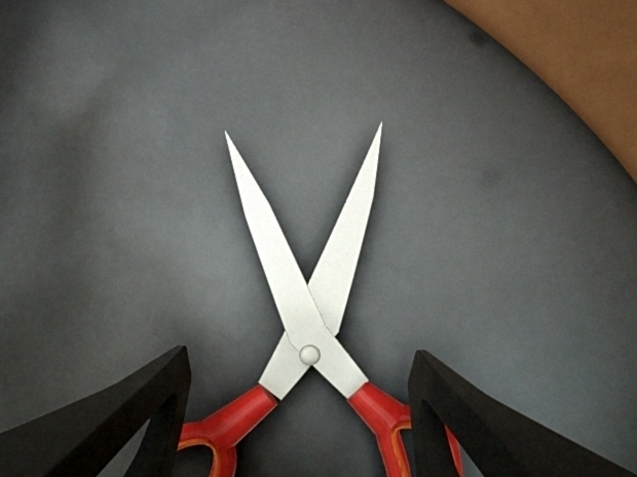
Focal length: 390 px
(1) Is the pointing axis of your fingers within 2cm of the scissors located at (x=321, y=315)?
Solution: yep
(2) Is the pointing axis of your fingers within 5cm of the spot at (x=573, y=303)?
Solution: nope
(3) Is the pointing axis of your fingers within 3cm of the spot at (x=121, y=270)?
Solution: nope
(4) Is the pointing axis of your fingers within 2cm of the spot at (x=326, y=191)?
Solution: nope
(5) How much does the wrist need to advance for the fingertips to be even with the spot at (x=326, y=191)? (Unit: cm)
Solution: around 5.1cm
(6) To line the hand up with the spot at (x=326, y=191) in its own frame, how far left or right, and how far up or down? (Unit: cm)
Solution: right: 0.8cm, then up: 3.7cm
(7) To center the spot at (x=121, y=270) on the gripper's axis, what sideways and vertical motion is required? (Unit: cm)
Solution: left: 6.9cm, then up: 1.1cm
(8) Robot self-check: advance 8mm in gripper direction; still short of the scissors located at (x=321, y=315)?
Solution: yep
